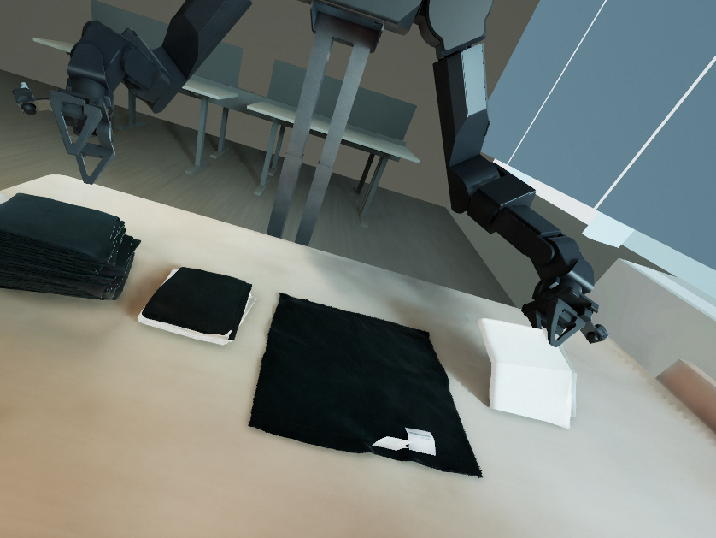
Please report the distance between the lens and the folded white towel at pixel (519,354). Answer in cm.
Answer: About 62.6 cm
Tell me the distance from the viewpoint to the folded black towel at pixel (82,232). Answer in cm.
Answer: About 43.1 cm
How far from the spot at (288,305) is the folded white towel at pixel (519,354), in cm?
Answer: About 39.9 cm
